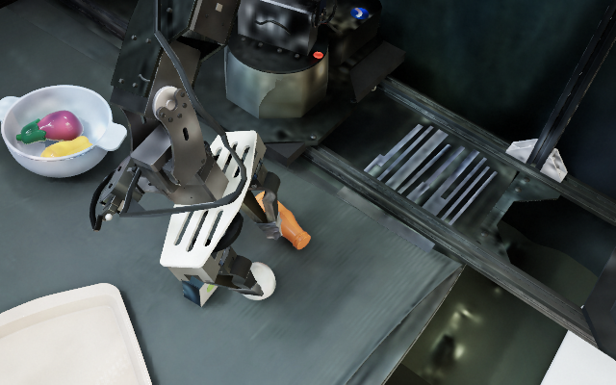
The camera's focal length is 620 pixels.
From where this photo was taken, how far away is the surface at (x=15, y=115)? about 718 millimeters
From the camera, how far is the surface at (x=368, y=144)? about 800 millimeters
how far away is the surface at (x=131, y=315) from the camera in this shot about 620 millimeters
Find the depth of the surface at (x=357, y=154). about 788 millimeters
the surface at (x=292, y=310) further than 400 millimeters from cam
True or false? true
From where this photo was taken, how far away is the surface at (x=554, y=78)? about 735 millimeters
